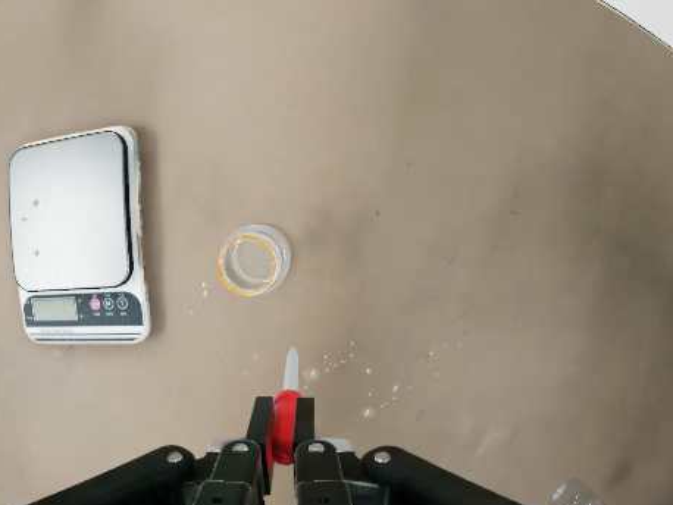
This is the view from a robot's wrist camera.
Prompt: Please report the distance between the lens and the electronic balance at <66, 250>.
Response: Around 32.6 cm.

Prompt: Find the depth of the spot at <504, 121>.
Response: Around 38.9 cm.

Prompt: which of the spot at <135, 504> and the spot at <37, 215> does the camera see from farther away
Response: The spot at <37, 215>.

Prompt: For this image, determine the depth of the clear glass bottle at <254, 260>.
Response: Around 37.0 cm.

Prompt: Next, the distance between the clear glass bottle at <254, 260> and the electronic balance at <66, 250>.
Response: Around 17.8 cm.

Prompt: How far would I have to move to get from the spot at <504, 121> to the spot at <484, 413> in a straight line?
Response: Around 30.4 cm.

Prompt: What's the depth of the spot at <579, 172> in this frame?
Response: Around 40.1 cm.

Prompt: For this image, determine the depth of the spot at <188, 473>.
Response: Around 9.7 cm.

